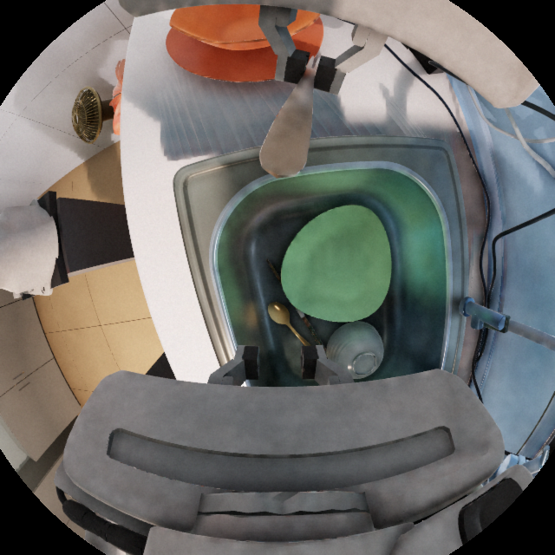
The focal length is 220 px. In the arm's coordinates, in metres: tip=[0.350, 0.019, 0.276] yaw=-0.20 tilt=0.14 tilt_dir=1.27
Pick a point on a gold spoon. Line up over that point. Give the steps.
Gold spoon: at (278, 314)
Where the gripper would land: (276, 274)
Gap right in the image ≈ 0.005 m
Gap up in the image ≈ -0.087 m
Image right, in the arm's axes = (cos(yaw), sin(yaw)) = (cos(-0.20), sin(-0.20)) = (0.980, -0.199)
Image up, in the arm's axes = (-sin(yaw), cos(yaw)) = (0.199, 0.980)
Move = gap right × image right + gap up × image up = 0.005 × (0.980, -0.199) + (-0.087) × (0.199, 0.980) = (-0.012, -0.086) m
New position = tip + move = (0.350, 0.019) + (-0.012, -0.086) = (0.338, -0.067) m
Length of the move = √((-0.012)² + (-0.086)²) = 0.087 m
Lined up before moving (within 0.02 m)? 0.087 ≥ 0.02, so no
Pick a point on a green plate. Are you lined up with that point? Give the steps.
Green plate: at (332, 244)
Where the gripper would land: (276, 274)
Gap right in the image ≈ 0.110 m
Gap up in the image ≈ 0.060 m
Image right, in the arm's axes = (cos(yaw), sin(yaw)) = (cos(-0.20), sin(-0.20)) = (0.980, -0.199)
Image up, in the arm's axes = (-sin(yaw), cos(yaw)) = (0.199, 0.980)
Move = gap right × image right + gap up × image up = 0.110 × (0.980, -0.199) + 0.060 × (0.199, 0.980) = (0.120, 0.037) m
New position = tip + move = (0.350, 0.019) + (0.120, 0.037) = (0.470, 0.056) m
Length of the move = √(0.120² + 0.037²) = 0.126 m
Lined up (within 0.02 m)? 0.126 ≥ 0.02, so no
